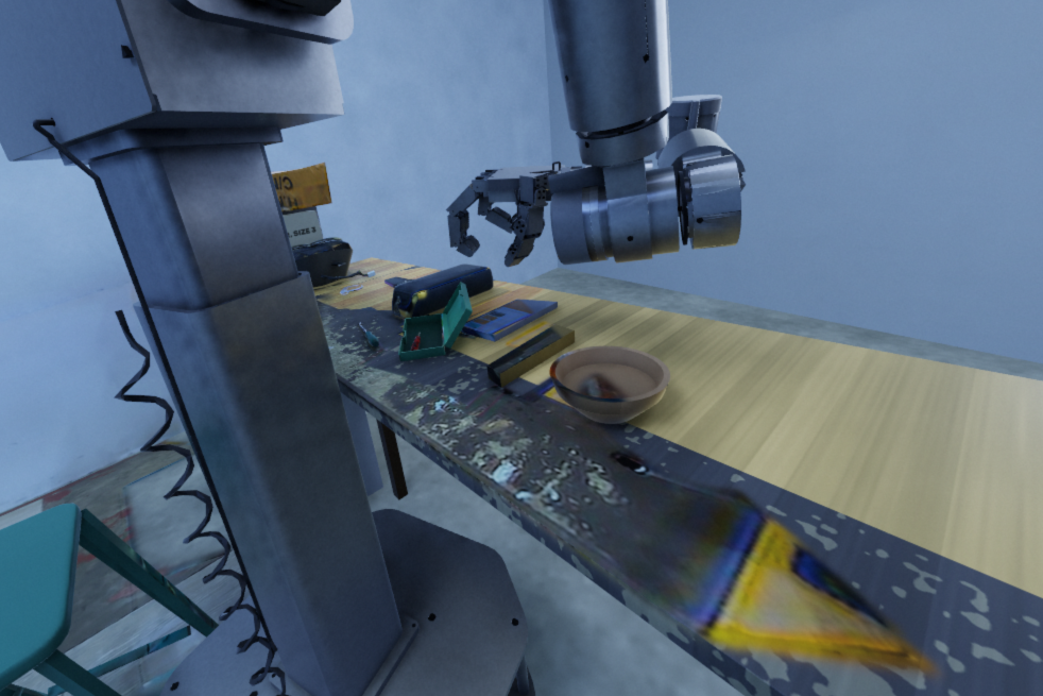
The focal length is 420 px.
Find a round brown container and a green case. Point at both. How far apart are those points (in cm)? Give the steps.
Round brown container: at (592, 376), depth ≈ 46.9 cm
Green case: at (430, 344), depth ≈ 67.0 cm
Gap across the image ≈ 19.9 cm
Depth gap = 67.0 - 46.9 = 20.1 cm
Total distance = sqrt(gap across the image^2 + depth gap^2) = sqrt(19.9^2 + 20.1^2) = 28.3 cm
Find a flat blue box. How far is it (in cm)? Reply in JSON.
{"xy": [506, 323], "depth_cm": 68.8}
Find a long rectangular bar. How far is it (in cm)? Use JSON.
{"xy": [526, 355], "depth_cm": 55.5}
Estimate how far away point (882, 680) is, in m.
0.21
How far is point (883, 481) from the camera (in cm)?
32.5
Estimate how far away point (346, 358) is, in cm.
66.4
